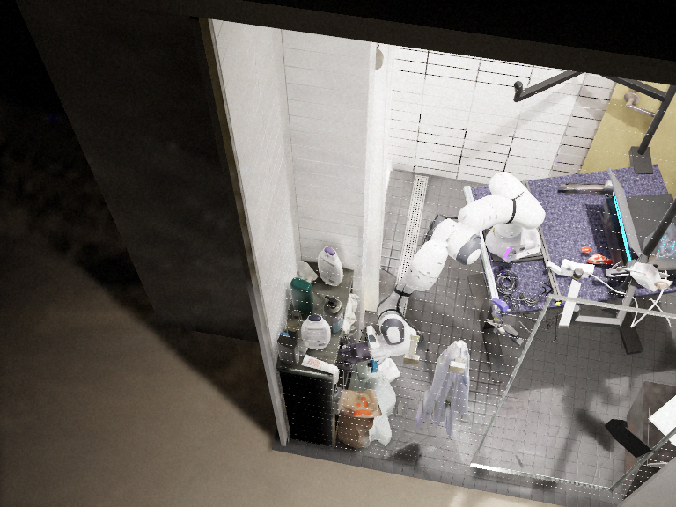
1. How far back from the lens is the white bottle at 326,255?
3.23 metres
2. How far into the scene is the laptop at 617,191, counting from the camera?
3.44 metres
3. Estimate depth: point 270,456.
4.10 metres
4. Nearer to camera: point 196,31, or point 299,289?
point 196,31
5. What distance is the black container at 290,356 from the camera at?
3.19 metres
